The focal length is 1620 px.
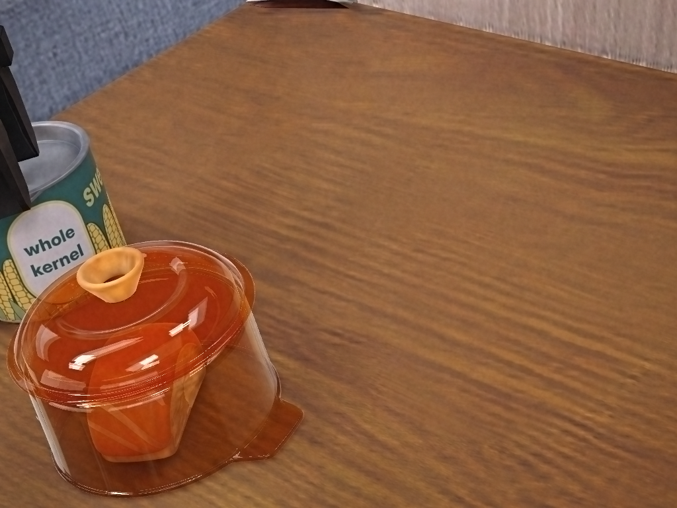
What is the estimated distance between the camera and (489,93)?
720 millimetres

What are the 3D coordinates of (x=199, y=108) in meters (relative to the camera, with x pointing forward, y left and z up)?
(0.781, 0.067, 0.070)

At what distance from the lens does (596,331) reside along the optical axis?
555 mm

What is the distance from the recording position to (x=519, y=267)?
599mm

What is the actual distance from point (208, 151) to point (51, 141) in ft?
0.296

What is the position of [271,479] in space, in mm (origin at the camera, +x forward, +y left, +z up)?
(532, 22, -74)

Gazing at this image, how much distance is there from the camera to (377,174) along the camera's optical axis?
0.684m

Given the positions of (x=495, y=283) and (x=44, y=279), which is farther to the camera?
(x=44, y=279)

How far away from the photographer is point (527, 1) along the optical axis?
0.740 metres

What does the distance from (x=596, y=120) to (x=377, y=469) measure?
219 millimetres

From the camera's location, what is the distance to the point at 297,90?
2.530ft

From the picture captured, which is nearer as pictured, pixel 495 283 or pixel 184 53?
pixel 495 283

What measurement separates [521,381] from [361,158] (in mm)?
185

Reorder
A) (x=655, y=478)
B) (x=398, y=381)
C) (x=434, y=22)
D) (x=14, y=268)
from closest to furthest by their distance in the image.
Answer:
(x=655, y=478)
(x=398, y=381)
(x=14, y=268)
(x=434, y=22)

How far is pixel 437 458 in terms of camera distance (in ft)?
1.708

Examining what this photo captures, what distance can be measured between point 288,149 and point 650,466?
282mm

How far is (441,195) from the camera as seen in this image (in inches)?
25.85

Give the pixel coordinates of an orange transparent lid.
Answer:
(164, 307)
